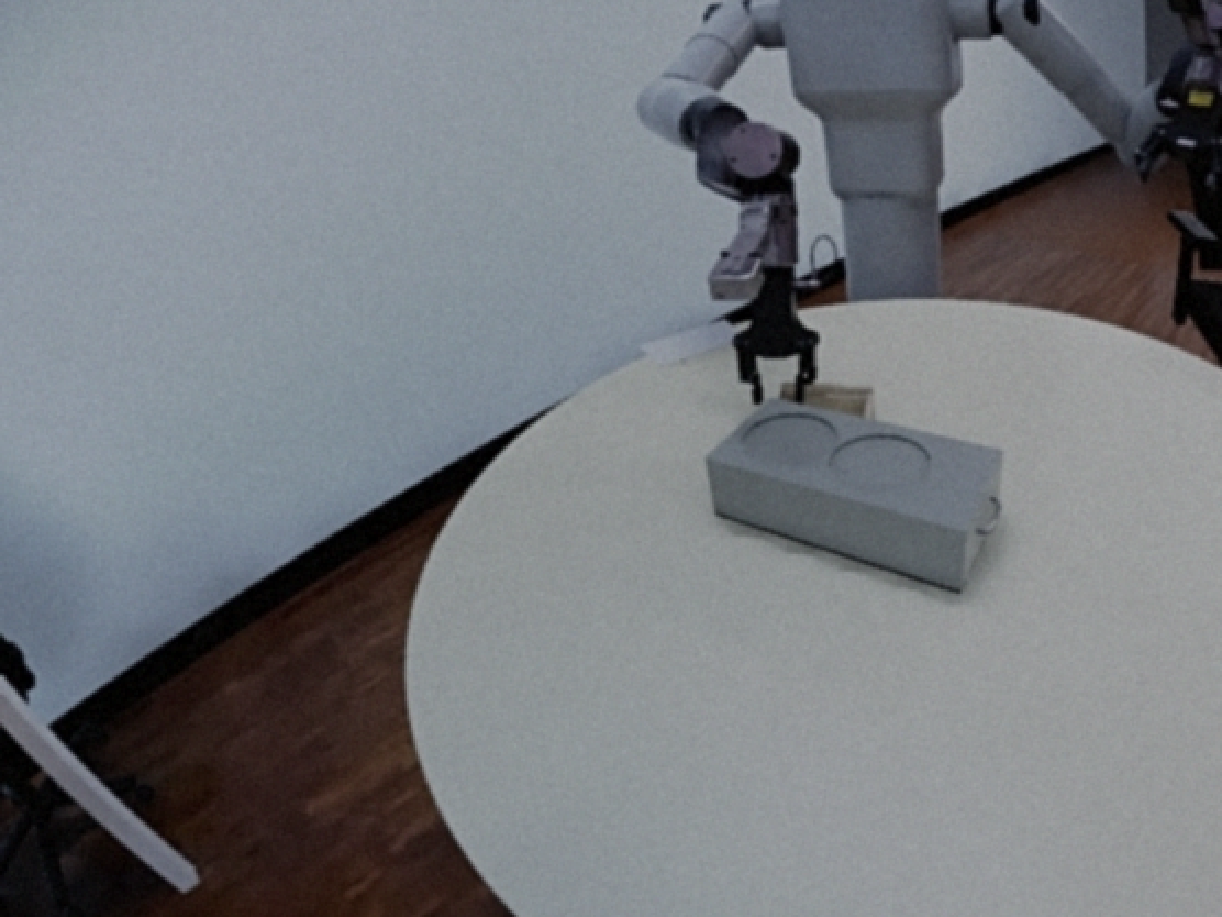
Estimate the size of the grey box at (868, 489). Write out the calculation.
Real span ≈ 26.3 cm
Opposite edges: (717, 446), (995, 525)
Span in pixels = sqrt((995 - 717)^2 + (525 - 446)^2) = 289 px
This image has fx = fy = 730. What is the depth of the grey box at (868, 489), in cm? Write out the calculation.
Distance from the camera = focal length * real span / span in pixels = 730 * 26.3 / 289 = 66.4 cm
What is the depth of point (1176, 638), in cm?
48.5
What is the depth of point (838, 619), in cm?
57.4
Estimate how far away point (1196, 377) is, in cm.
78.2
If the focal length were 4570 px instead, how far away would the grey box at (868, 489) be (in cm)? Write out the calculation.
Distance from the camera = focal length * real span / span in pixels = 4570 * 26.3 / 289 = 415.9 cm
